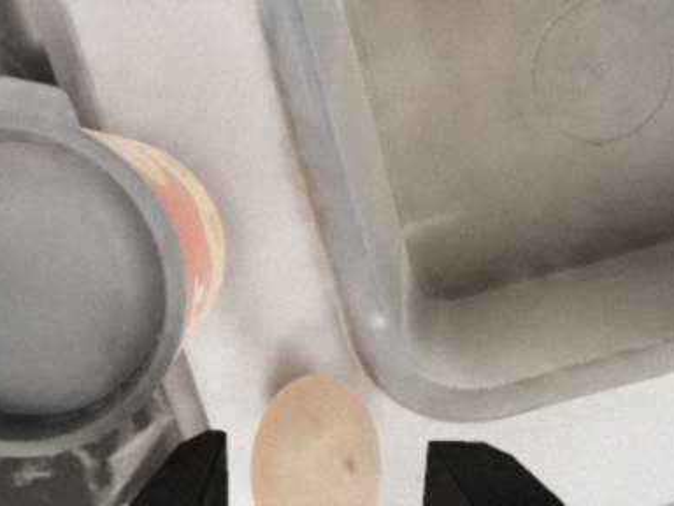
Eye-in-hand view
[INFO] wrist-cam TCP alignment to the point at 308,201: Left 0.006 m, up 0.063 m.
[INFO] jaw tip to the point at 367,473 distance: 0.014 m.
[INFO] gap fingertips the point at 313,227: 0.068 m.
[INFO] the point at 308,201 forward separation from the gripper tips along the tool axis: 0.038 m.
